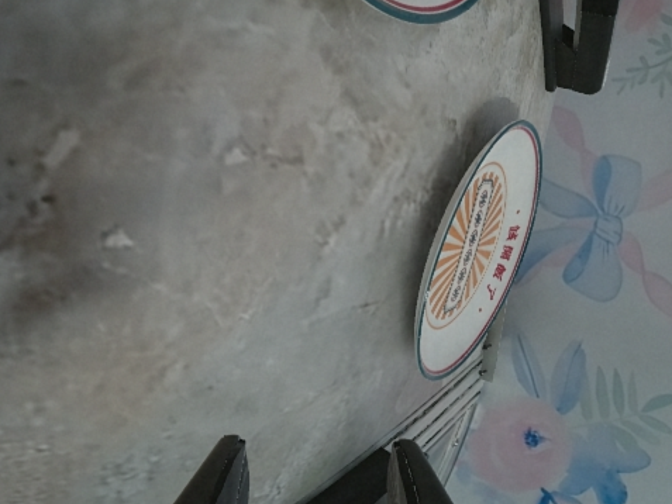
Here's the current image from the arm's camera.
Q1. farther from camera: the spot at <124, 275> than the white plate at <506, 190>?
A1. No

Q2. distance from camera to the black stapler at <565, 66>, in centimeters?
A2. 32.0

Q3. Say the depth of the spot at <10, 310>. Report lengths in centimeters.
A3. 9.8

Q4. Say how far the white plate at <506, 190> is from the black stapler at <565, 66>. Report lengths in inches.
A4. 4.4

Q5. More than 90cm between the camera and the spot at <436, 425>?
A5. No

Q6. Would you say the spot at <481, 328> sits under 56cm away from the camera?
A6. Yes

